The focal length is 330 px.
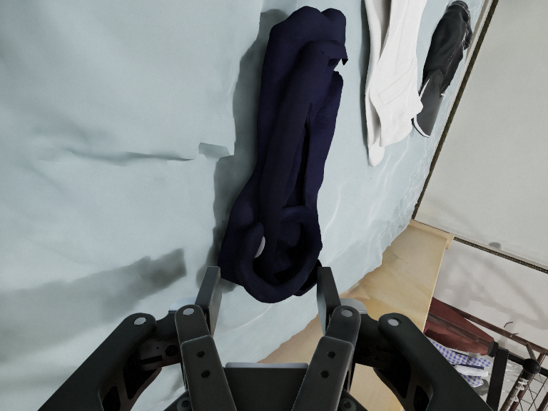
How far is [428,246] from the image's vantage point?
1.173 meters

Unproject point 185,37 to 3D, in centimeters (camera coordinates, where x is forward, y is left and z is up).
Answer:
(16.9, 4.5, 8.6)

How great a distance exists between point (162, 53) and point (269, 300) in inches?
6.50

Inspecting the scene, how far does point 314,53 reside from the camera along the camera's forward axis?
0.676 ft

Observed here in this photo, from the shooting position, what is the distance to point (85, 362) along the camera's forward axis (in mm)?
116

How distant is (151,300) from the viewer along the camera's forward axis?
214 millimetres

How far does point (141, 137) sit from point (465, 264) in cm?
188.3

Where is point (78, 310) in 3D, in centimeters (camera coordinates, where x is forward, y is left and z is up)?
(18.5, 10.9, -5.9)

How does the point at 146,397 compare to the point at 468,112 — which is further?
the point at 468,112

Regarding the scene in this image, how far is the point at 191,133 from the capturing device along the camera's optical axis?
19.2cm

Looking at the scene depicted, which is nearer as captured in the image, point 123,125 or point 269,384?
point 269,384

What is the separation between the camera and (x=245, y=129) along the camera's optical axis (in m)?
0.245

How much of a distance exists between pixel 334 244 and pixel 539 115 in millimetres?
1620

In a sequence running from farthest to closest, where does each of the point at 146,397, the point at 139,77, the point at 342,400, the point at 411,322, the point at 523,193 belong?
the point at 523,193 → the point at 146,397 → the point at 139,77 → the point at 411,322 → the point at 342,400

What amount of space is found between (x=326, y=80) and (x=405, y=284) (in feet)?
2.058

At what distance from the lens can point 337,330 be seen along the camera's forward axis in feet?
0.433

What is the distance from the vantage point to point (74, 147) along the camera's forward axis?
0.514 feet
